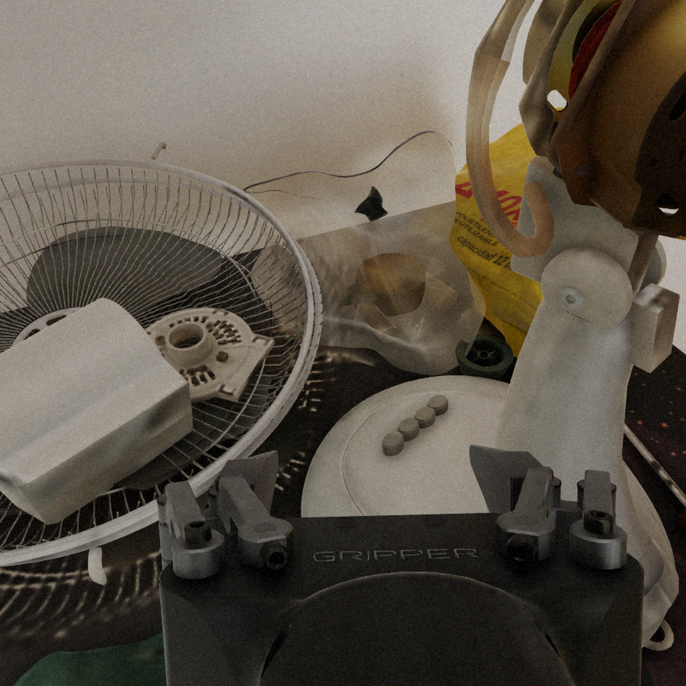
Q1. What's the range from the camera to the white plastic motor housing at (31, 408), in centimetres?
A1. approximately 34.5 centimetres

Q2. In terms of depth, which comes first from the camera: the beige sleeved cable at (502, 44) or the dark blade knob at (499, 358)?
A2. the beige sleeved cable

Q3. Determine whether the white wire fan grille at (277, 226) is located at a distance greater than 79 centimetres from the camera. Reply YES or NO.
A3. NO

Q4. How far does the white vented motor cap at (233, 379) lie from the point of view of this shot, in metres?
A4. approximately 0.465 metres

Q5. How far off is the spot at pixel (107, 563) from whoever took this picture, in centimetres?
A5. approximately 40.1 centimetres

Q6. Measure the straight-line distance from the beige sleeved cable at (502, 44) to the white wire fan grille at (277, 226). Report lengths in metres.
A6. approximately 0.367 metres

